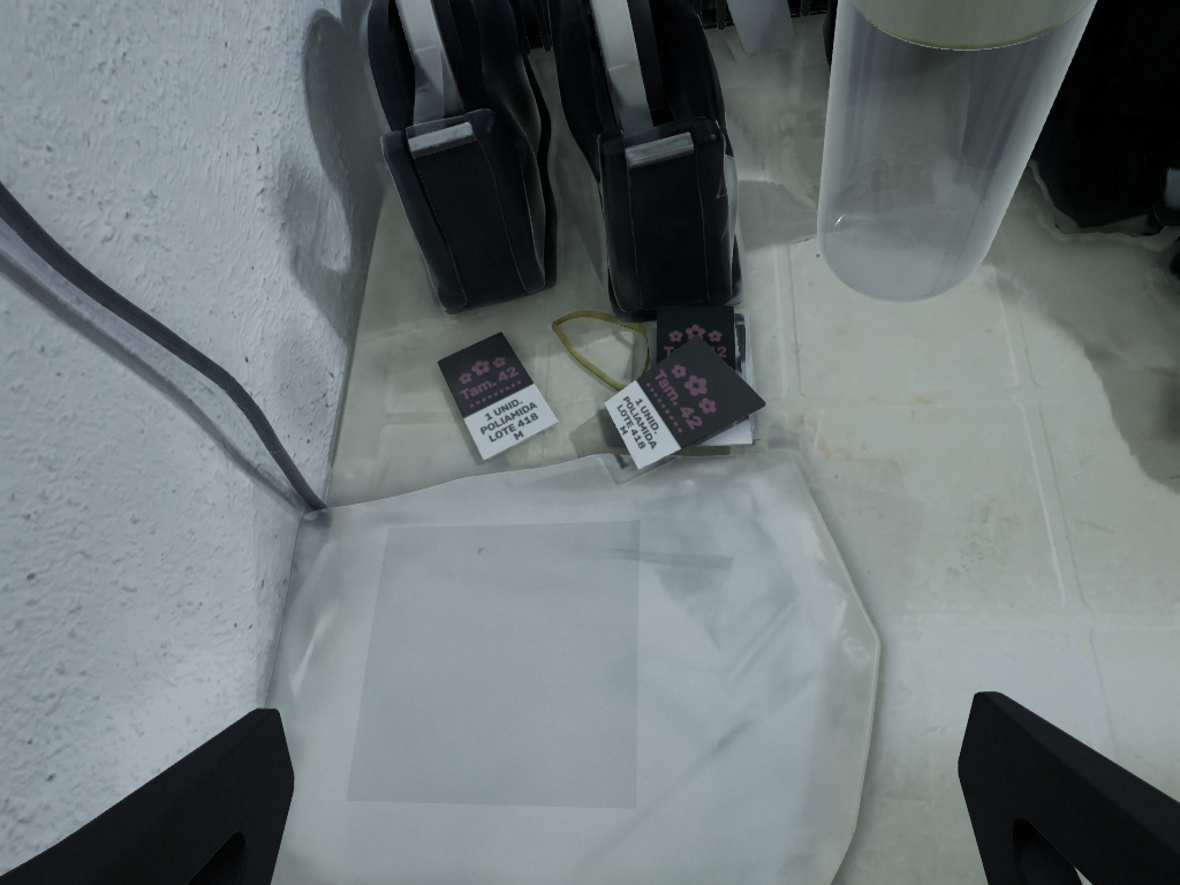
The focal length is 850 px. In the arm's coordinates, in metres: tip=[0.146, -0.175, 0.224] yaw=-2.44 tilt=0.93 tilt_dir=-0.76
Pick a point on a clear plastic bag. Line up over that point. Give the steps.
Clear plastic bag: at (513, 628)
Going straight down, the gripper lands at: (711, 823)
Gap right in the picture ≈ -0.082 m
Gap up in the picture ≈ 0.077 m
Picture right, in the arm's axes = (cos(yaw), sin(yaw)) = (cos(-2.44), sin(-2.44)) = (-0.764, -0.645)
Picture up, in the arm's axes = (-sin(yaw), cos(yaw)) = (0.645, -0.764)
Move = gap right × picture right + gap up × picture up = -0.082 × (-0.764, -0.645) + 0.077 × (0.645, -0.764) = (0.112, -0.006) m
New position = tip + move = (0.146, -0.175) + (0.112, -0.006) = (0.258, -0.181) m
Length of the move = √(0.112² + (-0.006)²) = 0.112 m
Already lined up (within 0.02 m)? 0.112 ≥ 0.02, so no
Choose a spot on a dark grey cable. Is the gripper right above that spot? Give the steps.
Dark grey cable: at (13, 212)
Going straight down, the gripper lands at: (711, 823)
Gap right in the picture ≈ -0.173 m
Gap up in the picture ≈ 0.144 m
Picture right, in the arm's axes = (cos(yaw), sin(yaw)) = (cos(-2.44), sin(-2.44)) = (-0.764, -0.645)
Picture up, in the arm's axes = (-sin(yaw), cos(yaw)) = (0.645, -0.764)
Move = gap right × picture right + gap up × picture up = -0.173 × (-0.764, -0.645) + 0.144 × (0.645, -0.764) = (0.225, 0.002) m
New position = tip + move = (0.146, -0.175) + (0.225, 0.002) = (0.371, -0.173) m
Length of the move = √(0.225² + 0.002²) = 0.225 m
Lined up (within 0.02 m)? 0.225 ≥ 0.02, so no
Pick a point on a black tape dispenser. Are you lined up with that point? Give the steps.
Black tape dispenser: at (497, 221)
Going straight down, the gripper lands at: (711, 823)
Gap right in the picture ≈ -0.089 m
Gap up in the picture ≈ 0.269 m
Picture right, in the arm's axes = (cos(yaw), sin(yaw)) = (cos(-2.44), sin(-2.44)) = (-0.764, -0.645)
Picture up, in the arm's axes = (-sin(yaw), cos(yaw)) = (0.645, -0.764)
Move = gap right × picture right + gap up × picture up = -0.089 × (-0.764, -0.645) + 0.269 × (0.645, -0.764) = (0.242, -0.148) m
New position = tip + move = (0.146, -0.175) + (0.242, -0.148) = (0.388, -0.323) m
Length of the move = √(0.242² + (-0.148)²) = 0.284 m
Lined up (within 0.02 m)? 0.284 ≥ 0.02, so no
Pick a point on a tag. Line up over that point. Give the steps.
Tag: at (686, 396)
Going straight down, the gripper lands at: (711, 823)
Gap right in the picture ≈ -0.002 m
Gap up in the picture ≈ 0.184 m
Picture right, in the arm's axes = (cos(yaw), sin(yaw)) = (cos(-2.44), sin(-2.44)) = (-0.764, -0.645)
Picture up, in the arm's axes = (-sin(yaw), cos(yaw)) = (0.645, -0.764)
Move = gap right × picture right + gap up × picture up = -0.002 × (-0.764, -0.645) + 0.184 × (0.645, -0.764) = (0.120, -0.139) m
New position = tip + move = (0.146, -0.175) + (0.120, -0.139) = (0.266, -0.314) m
Length of the move = √(0.120² + (-0.139)²) = 0.184 m
Already lined up (within 0.02 m)? 0.184 ≥ 0.02, so no
